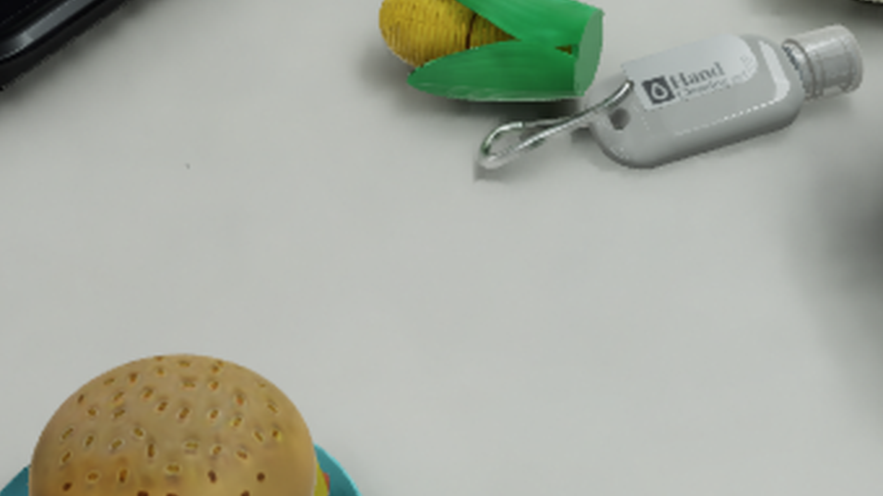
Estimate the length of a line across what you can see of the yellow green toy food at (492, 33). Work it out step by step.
Real span ~ 7.6 cm
Endpoints: (381, 33), (602, 33)
Apparent span = 602 - 381 = 221 px
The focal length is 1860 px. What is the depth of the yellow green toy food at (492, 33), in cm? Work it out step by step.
Distance = focal length * real span / apparent span = 1860 * 7.6 / 221 = 64.0 cm
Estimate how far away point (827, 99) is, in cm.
65.6
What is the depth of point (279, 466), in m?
0.43
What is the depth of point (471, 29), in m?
0.63
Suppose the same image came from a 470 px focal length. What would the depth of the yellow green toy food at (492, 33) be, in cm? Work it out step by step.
Distance = focal length * real span / apparent span = 470 * 7.6 / 221 = 16.2 cm
